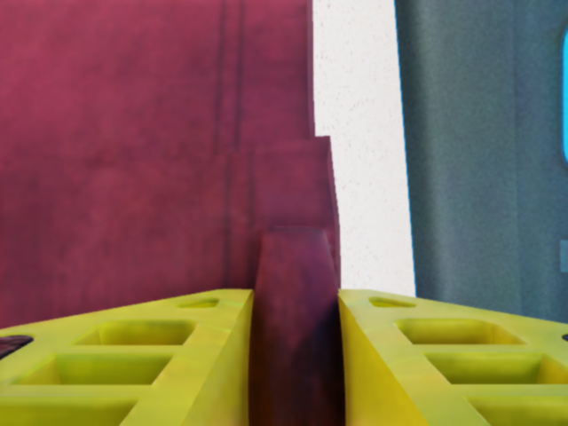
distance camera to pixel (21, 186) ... 11 centimetres
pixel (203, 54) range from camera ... 12 centimetres
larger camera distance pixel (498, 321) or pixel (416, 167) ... pixel (416, 167)
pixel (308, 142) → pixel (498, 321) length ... 5 centimetres
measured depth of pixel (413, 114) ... 58 centimetres
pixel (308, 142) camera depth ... 11 centimetres
